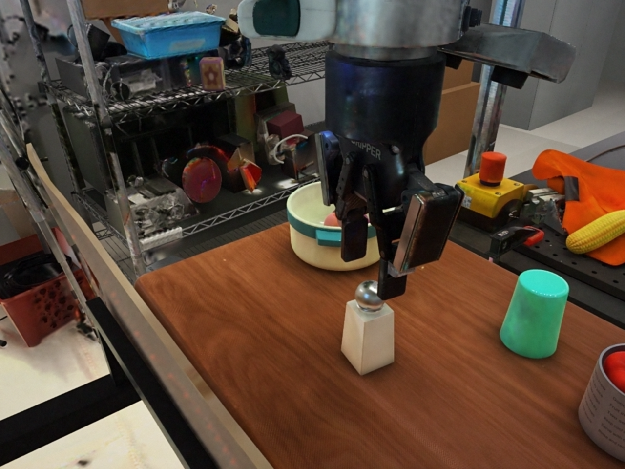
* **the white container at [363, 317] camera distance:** 38.5 cm
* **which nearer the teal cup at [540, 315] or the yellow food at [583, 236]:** the teal cup
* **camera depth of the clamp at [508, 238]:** 60.8 cm
